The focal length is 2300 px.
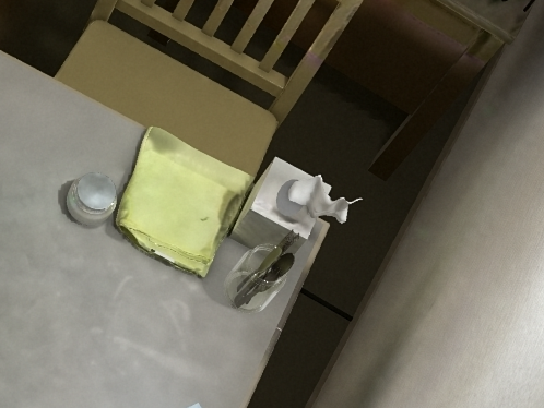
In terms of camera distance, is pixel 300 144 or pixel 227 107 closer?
pixel 227 107

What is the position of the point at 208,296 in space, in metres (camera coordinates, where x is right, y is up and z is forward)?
(-0.106, -0.154, 3.840)

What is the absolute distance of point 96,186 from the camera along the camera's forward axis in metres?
3.788

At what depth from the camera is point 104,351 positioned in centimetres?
374.7

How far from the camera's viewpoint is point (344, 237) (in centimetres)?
482.1

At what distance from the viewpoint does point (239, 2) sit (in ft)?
15.238

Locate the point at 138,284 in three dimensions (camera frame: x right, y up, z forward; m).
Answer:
(-0.221, -0.133, 3.811)

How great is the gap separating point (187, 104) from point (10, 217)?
62.9cm

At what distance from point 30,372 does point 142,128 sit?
49.0cm

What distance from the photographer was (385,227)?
15.938 feet

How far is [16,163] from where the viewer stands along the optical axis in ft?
12.571

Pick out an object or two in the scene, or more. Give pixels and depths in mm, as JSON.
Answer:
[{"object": "yellow green cloth", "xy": [186, 229], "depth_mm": 3845}, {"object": "tissue sheet", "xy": [316, 190], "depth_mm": 3780}, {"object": "silver round jar lid", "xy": [89, 190], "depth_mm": 3781}, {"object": "chair", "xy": [247, 131], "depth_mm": 4333}]

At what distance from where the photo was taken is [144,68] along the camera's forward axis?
432.1 cm

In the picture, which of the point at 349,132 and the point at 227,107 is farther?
the point at 349,132

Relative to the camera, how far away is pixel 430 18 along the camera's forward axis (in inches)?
172.81

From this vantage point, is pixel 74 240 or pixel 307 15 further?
pixel 307 15

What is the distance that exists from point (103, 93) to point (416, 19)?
0.624 meters

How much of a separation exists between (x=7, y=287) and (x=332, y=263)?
118.6cm
